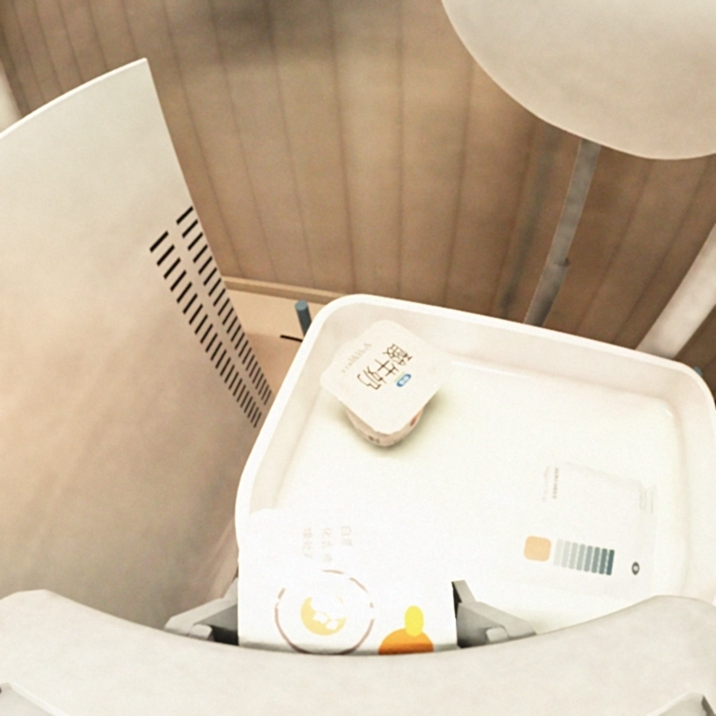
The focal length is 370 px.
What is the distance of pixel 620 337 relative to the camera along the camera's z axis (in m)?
0.491

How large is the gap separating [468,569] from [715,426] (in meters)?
0.226

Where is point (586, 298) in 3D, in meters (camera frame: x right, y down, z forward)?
(0.337, -0.087, 0.462)

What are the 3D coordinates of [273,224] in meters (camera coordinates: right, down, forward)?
(-0.132, -0.209, 0.537)

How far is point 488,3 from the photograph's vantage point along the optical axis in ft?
0.292

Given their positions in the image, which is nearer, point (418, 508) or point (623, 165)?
point (418, 508)

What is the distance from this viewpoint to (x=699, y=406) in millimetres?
210

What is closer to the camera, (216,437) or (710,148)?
(710,148)

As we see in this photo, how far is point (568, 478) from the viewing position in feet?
0.732

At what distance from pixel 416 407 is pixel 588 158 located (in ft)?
0.649

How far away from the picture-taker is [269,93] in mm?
361

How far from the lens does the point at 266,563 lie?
0.316 feet

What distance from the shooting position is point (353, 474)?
0.811 feet

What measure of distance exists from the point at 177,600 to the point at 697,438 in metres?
0.473

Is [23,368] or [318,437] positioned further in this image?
[318,437]

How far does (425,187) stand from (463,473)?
1.125ft

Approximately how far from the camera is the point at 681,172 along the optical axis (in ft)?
0.870

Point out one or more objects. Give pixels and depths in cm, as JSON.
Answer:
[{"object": "white packet", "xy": [576, 542], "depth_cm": 19.6}, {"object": "white yogurt cup", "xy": [392, 388], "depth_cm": 21.5}]
